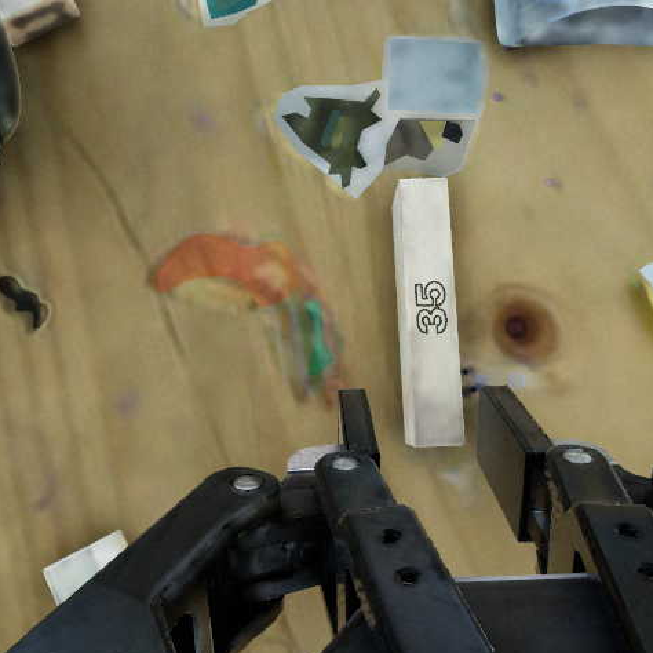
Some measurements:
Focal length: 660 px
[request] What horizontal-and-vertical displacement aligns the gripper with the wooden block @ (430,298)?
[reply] 5 millimetres right; 28 millimetres up
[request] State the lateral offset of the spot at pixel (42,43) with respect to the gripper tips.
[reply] 117 millimetres left
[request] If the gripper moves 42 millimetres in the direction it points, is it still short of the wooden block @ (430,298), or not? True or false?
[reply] false
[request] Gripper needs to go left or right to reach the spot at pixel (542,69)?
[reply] right
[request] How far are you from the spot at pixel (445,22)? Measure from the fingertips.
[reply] 136 millimetres
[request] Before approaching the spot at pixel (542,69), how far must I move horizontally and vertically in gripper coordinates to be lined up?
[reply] 49 millimetres right; 91 millimetres up
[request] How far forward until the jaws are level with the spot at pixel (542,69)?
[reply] 75 millimetres
